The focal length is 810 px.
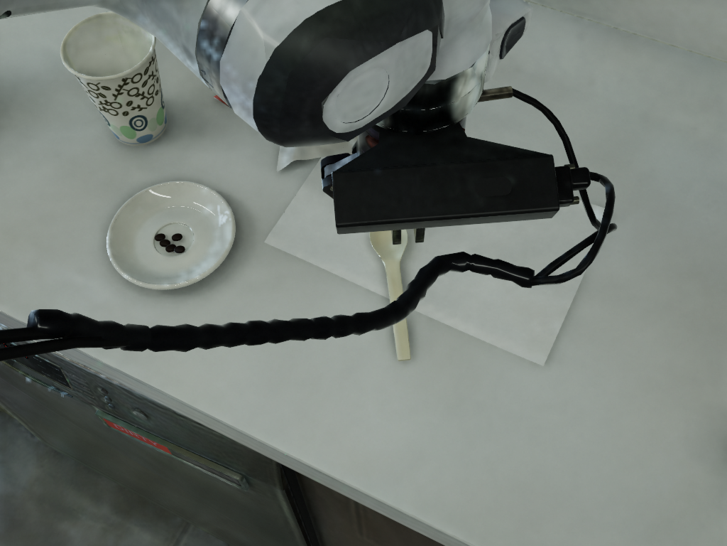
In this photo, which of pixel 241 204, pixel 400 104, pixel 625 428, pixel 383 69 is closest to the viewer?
pixel 383 69

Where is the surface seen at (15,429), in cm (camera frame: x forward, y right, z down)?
(159.8, -68.4, 30.6)

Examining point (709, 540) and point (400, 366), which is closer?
point (709, 540)

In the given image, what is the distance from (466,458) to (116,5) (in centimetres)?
43.0

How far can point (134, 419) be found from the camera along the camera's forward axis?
0.813 meters

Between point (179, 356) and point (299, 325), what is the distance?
1.197 feet

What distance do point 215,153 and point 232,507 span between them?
44.8cm

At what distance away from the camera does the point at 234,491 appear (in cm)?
90.6

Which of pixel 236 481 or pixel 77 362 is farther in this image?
pixel 236 481

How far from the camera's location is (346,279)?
2.456 feet

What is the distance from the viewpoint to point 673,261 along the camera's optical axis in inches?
29.50

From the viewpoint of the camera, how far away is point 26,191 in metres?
0.814

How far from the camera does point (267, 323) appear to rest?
1.209 ft

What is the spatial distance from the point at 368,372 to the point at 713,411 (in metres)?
0.289

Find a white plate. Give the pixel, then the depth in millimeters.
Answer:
[152,216], 788 millimeters

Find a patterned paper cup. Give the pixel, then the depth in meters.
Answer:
[89, 49], 0.794 meters

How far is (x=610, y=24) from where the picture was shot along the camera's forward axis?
2.971 ft

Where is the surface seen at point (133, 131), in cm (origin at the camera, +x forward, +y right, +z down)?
(81.7, -23.1, -14.2)

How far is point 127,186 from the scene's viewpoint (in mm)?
813
